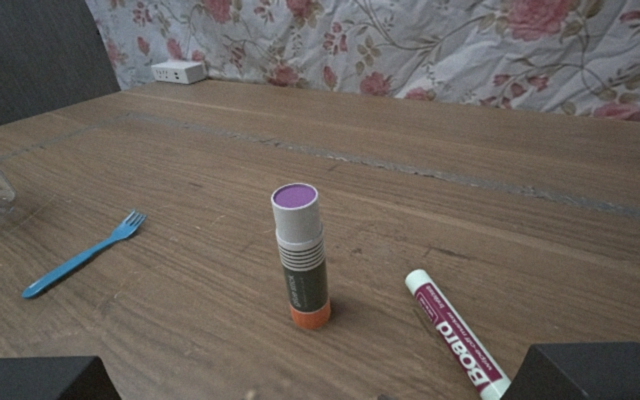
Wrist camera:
As far as I can tell, the white box @ (180,70) is 0.794 metres from the camera.
Point (424,299) is more remote from the camera than the dark red marker @ (488,374) by 0.044 metres.
For the blue fork @ (124,232) versus the glue stick @ (291,200), closer to the camera is the glue stick.
The distance of the glue stick @ (291,200) from the white box @ (180,70) is about 0.789 metres.
From the lens, point (515,145) is about 0.403 metres away.
